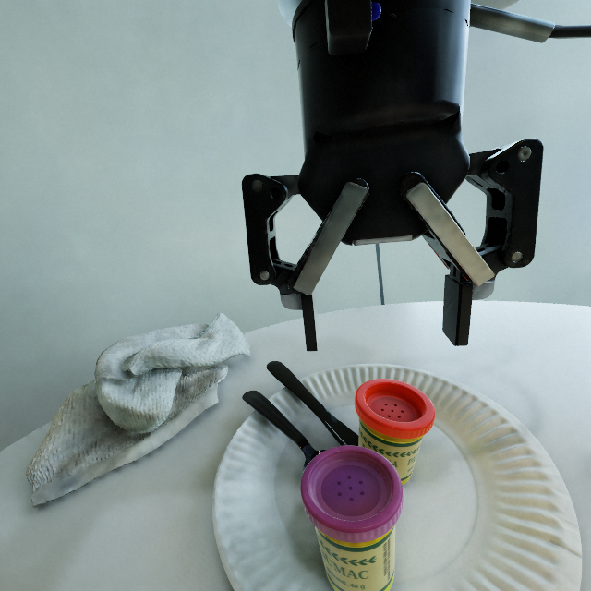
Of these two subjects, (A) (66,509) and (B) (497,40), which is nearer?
(A) (66,509)

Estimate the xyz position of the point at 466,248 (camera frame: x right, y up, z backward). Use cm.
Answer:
(8.2, 2.2, -14.2)

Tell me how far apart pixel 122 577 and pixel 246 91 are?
0.732m

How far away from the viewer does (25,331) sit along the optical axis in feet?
1.989

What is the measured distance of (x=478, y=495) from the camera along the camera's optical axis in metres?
0.188

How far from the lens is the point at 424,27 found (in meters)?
0.106

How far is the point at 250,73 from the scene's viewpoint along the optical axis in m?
0.604

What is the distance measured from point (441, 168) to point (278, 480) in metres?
0.233

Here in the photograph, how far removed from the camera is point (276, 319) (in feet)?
2.501

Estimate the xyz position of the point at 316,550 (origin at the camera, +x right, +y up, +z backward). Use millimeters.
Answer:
(12, -152, -176)

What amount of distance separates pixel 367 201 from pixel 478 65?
2.961ft

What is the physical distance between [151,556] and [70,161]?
25.44 inches

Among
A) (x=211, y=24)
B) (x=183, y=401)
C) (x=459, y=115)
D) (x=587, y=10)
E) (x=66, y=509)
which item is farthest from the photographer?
(x=587, y=10)

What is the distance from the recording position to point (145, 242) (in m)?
0.628

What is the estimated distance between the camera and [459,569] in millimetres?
155

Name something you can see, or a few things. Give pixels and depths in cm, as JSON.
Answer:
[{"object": "cloth", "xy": [136, 381], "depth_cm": 31.7}]

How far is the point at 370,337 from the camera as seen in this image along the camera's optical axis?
0.409m

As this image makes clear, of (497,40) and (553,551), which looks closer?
(553,551)
